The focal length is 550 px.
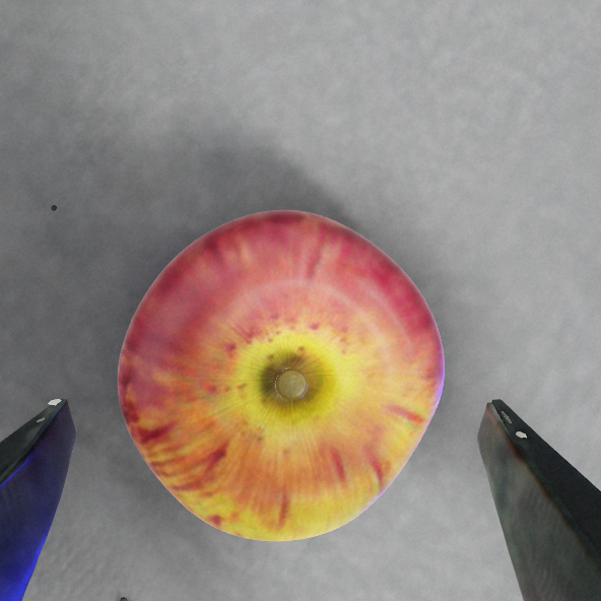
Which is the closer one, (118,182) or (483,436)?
(483,436)

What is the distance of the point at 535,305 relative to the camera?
0.164m

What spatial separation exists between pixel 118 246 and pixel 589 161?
0.466 ft

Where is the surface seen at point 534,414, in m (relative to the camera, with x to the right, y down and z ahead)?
(0.070, 0.034, 0.165)

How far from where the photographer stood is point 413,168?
0.164 meters

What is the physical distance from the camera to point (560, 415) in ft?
0.540

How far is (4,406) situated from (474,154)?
15.9 centimetres

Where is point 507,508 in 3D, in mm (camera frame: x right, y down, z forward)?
(40, 40, 106)

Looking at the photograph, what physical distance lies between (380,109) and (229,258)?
0.087m

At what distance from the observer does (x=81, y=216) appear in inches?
6.52

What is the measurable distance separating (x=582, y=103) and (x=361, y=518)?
140 mm

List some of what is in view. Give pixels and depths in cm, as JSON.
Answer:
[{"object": "red apple", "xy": [264, 366], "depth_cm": 10.9}]

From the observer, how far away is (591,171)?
6.45 inches

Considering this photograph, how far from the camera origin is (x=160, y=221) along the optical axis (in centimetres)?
16.5

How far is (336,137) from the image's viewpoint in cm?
16.5

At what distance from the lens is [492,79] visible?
0.538 ft

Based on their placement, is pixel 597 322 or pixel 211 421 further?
pixel 597 322
